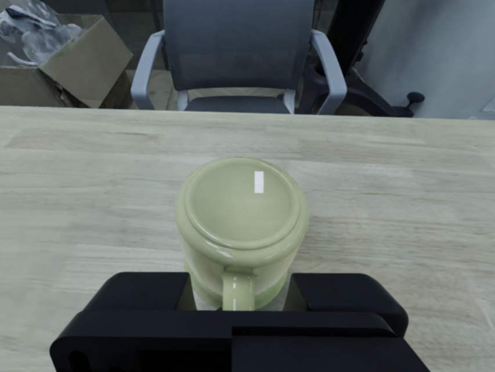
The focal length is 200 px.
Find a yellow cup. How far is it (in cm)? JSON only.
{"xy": [245, 201], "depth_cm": 12.0}
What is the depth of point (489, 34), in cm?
82.1
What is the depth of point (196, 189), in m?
0.13
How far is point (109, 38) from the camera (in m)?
1.35
